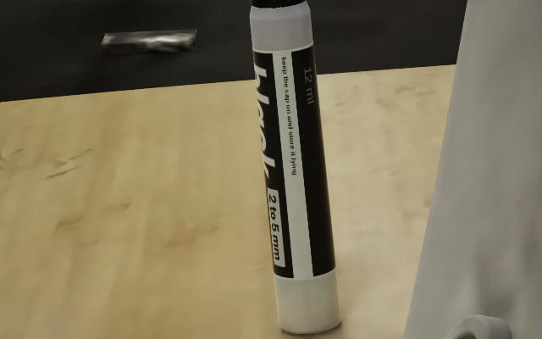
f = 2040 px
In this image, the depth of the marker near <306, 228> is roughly 0.559m.
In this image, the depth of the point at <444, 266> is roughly 0.245m.
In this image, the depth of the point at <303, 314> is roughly 0.566m.
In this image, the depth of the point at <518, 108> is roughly 0.242m.
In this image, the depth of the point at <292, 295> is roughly 0.565m.
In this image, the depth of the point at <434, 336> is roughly 0.239m.
